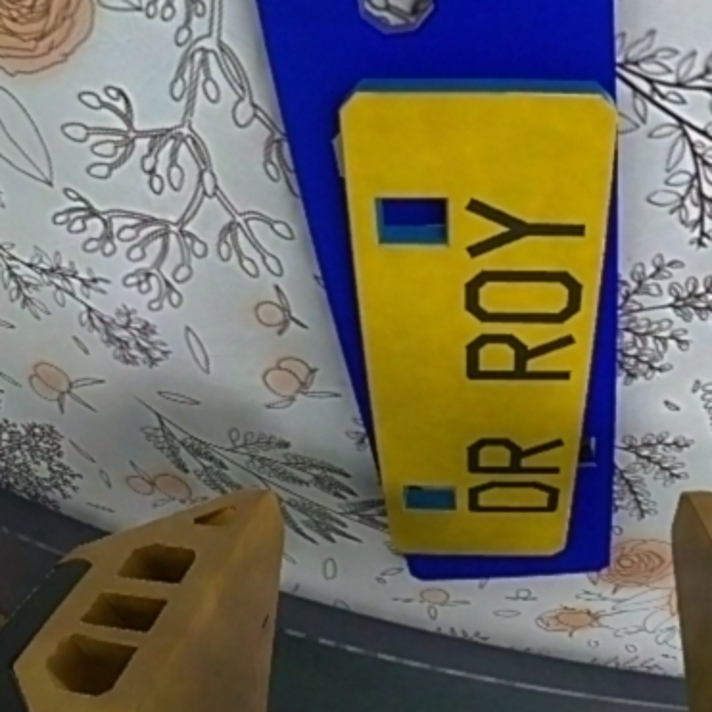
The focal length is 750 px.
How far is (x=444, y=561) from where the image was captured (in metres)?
0.207

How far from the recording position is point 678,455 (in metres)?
0.178

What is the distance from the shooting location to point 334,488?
20.3 cm

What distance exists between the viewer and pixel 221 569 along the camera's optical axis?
0.104 metres

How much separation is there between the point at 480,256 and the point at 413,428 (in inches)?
1.85

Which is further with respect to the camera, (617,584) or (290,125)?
(617,584)

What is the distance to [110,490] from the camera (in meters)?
0.221

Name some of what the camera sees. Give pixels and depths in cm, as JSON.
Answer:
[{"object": "roy plate", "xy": [517, 254], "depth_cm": 12.9}]

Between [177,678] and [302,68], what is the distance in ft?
0.311

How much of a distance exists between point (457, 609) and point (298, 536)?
6.1cm

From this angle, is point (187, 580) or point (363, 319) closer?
point (187, 580)

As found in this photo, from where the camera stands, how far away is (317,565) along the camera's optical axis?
0.230 m

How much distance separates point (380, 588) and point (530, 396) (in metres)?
0.111

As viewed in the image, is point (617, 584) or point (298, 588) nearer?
point (617, 584)

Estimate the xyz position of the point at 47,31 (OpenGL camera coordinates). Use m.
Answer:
(-0.062, 0.061, -0.129)

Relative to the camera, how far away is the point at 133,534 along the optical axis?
0.113 meters

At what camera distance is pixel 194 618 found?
0.308 ft

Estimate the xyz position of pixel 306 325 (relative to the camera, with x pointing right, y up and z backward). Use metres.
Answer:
(-0.011, 0.007, -0.166)
